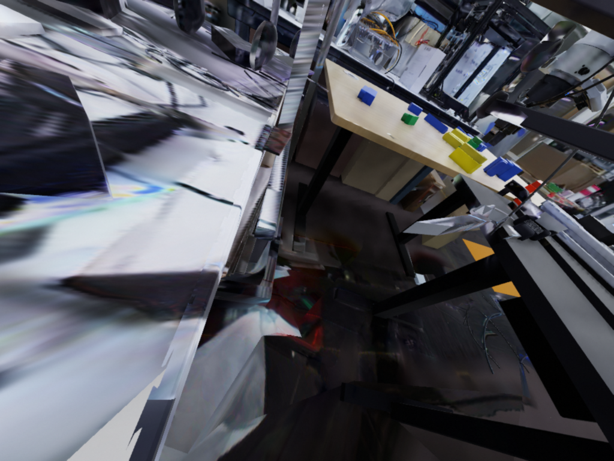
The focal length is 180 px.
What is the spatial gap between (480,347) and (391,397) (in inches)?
35.17

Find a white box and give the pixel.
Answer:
[420, 62]

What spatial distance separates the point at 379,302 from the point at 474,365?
779 millimetres

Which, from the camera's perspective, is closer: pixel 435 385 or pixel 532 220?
pixel 532 220

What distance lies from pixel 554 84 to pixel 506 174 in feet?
1.366

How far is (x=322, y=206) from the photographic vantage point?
1467 millimetres

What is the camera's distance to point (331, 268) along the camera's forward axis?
1.147m

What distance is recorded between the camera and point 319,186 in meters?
1.076

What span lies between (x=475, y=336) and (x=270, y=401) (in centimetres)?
145.4

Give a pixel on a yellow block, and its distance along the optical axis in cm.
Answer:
(461, 156), 63.5 cm

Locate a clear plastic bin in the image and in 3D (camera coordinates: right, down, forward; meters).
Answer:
(378,50), at (0.415, -1.052, 1.050)

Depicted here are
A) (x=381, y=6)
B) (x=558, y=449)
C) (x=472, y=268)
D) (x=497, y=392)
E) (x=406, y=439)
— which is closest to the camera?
(x=558, y=449)

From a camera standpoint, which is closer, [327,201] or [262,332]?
[262,332]

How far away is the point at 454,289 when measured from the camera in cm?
69.2

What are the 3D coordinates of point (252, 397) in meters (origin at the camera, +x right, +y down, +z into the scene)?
(-0.206, 0.625, 0.676)

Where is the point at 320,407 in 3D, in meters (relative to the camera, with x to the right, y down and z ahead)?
(0.055, 0.720, 0.731)

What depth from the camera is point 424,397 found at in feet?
2.965

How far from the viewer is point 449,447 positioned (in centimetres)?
81.8

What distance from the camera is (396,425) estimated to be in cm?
79.2

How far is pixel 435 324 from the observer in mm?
1197
